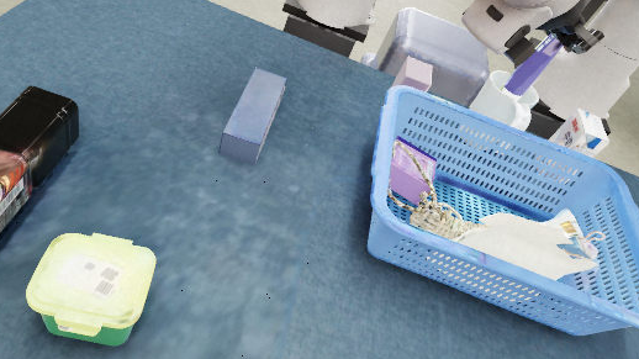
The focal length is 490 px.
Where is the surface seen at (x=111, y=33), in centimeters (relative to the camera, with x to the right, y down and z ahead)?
(-32.1, -22.5, 72.3)

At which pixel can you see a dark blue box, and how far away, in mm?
(253, 131), 627 mm

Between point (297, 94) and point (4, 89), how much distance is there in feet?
1.365

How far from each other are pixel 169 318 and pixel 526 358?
40.4cm

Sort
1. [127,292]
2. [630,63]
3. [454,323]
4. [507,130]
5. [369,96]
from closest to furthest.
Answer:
[127,292], [454,323], [507,130], [369,96], [630,63]

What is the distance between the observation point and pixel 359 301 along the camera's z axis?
56.1 centimetres

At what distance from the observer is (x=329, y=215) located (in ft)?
2.073

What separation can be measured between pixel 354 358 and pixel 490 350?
0.169 meters

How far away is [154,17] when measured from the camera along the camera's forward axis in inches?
31.06

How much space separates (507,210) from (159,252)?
508 mm

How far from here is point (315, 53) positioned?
2.885 feet

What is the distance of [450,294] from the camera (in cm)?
61.6

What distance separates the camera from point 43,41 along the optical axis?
66.0cm

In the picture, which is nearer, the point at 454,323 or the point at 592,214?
the point at 454,323

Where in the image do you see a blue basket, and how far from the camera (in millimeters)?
(402, 104), 701 millimeters

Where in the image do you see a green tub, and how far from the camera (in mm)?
[88, 286], 385 mm

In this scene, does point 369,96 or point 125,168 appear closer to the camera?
point 125,168

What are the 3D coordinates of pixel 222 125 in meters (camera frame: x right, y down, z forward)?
(-0.136, -0.076, 0.674)

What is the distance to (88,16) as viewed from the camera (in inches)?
28.80

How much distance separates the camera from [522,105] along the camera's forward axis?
0.765m
